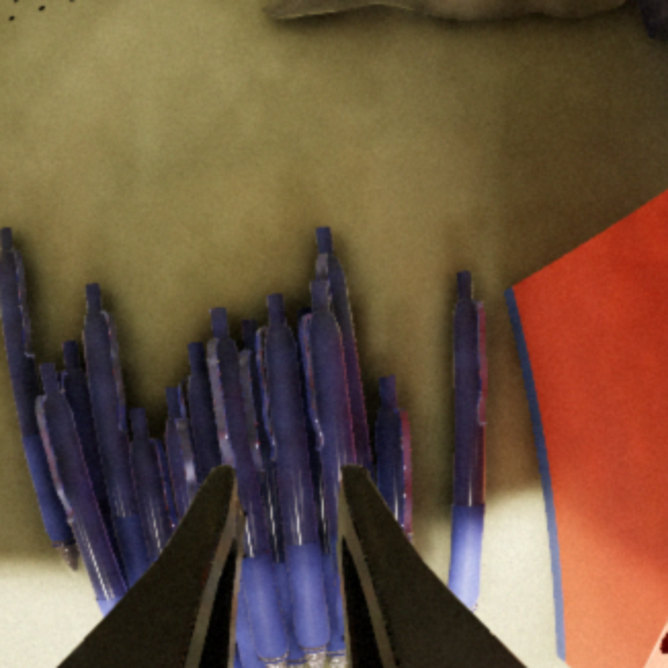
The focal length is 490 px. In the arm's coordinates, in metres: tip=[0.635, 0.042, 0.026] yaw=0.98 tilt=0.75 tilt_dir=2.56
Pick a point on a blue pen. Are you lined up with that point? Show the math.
Blue pen: at (468, 365)
Going straight down, the gripper lands at: (289, 455)
Error right in the image ≈ 0.064 m
Error up in the image ≈ 0.028 m
Image right, in the arm's axes = (cos(yaw), sin(yaw)) = (cos(0.98), sin(0.98)) = (0.557, 0.830)
Image up, in the arm's axes = (-sin(yaw), cos(yaw)) = (-0.830, 0.557)
Move = error right * image right + error up * image up = 0.064 * (0.557, 0.830) + 0.028 * (-0.830, 0.557) = (0.012, 0.069) m
Goal = tip + move = (0.635, 0.042) + (0.012, 0.069) = (0.647, 0.111) m
Distance to move = sqrt(0.012^2 + 0.069^2) = 0.070 m
Lined up (within 0.02 m)? 0.070 >= 0.02, so no
